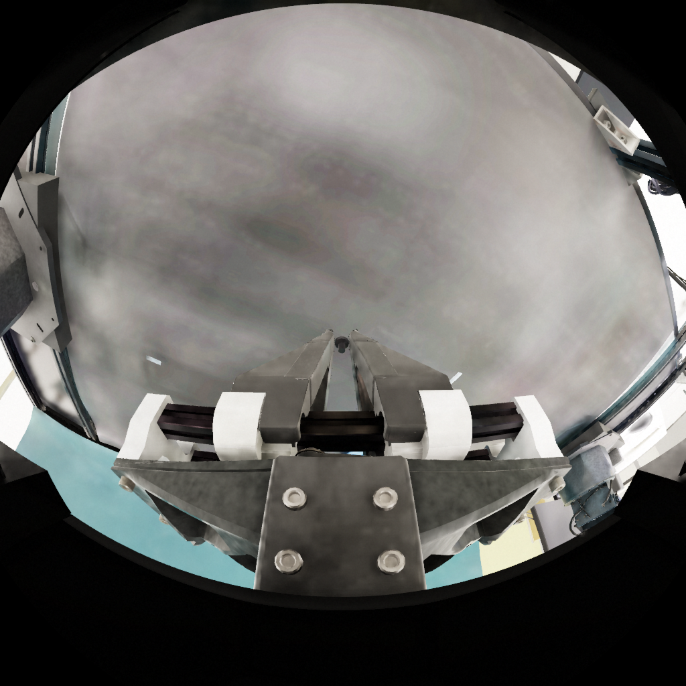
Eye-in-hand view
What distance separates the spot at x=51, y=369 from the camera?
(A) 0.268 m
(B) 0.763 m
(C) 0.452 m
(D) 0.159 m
(A) 0.268 m

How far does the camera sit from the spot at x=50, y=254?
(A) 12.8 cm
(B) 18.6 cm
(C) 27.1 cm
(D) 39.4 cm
(A) 12.8 cm

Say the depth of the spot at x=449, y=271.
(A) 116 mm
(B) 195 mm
(B) 195 mm

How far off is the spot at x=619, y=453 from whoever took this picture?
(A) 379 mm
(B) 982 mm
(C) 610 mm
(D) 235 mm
(A) 379 mm

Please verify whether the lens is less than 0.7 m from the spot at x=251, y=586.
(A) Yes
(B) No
(A) Yes

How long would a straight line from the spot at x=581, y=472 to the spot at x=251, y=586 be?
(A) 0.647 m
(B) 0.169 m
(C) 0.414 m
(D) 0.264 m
(A) 0.647 m

